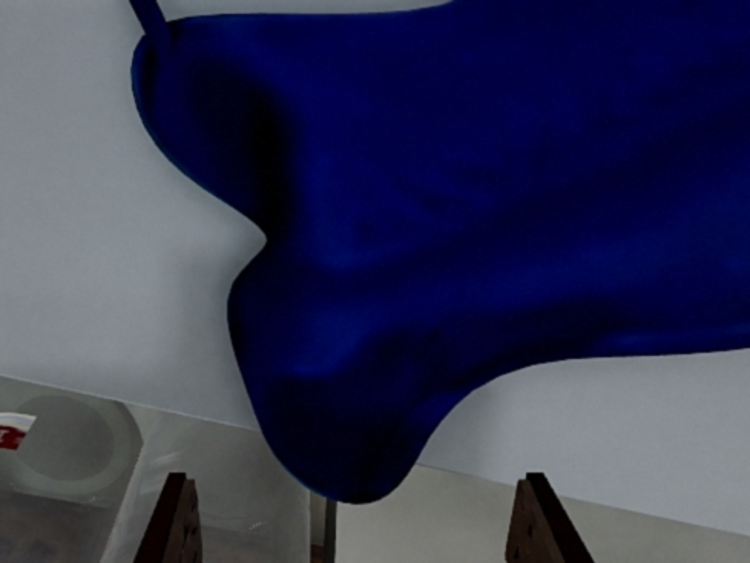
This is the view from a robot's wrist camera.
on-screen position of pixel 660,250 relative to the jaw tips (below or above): above
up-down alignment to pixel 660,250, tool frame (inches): 2.1 up
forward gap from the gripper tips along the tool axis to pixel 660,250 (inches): 0.8
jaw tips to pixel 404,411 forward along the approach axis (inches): 0.8
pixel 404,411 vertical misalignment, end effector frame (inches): 0.6 up
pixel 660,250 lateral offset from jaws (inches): 2.5 to the right
